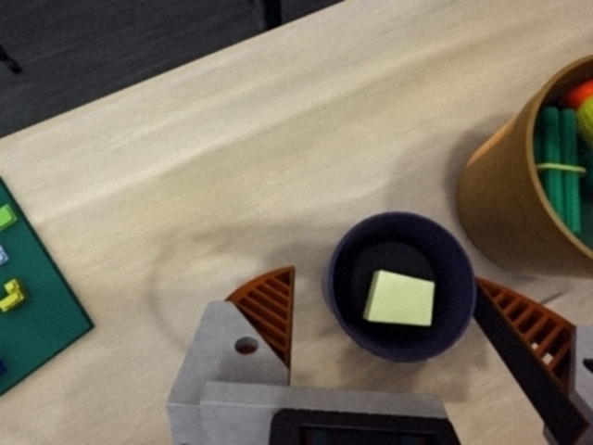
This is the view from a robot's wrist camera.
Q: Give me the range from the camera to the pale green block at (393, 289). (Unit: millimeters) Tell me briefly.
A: 161 mm or so.
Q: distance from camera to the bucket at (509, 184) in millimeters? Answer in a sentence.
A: I'd say 186 mm.
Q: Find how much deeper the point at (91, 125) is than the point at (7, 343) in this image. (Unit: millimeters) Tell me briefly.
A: Approximately 39 mm.
